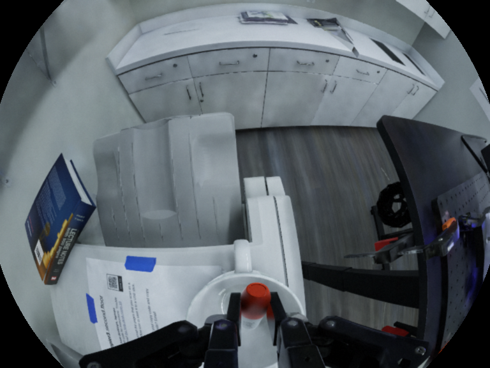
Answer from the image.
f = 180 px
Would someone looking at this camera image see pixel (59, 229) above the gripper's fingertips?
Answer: yes
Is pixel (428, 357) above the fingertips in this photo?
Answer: no
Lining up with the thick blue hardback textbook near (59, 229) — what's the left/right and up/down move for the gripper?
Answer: left: 0.364 m / up: 0.009 m
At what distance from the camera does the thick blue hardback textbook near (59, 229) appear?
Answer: around 0.198 m
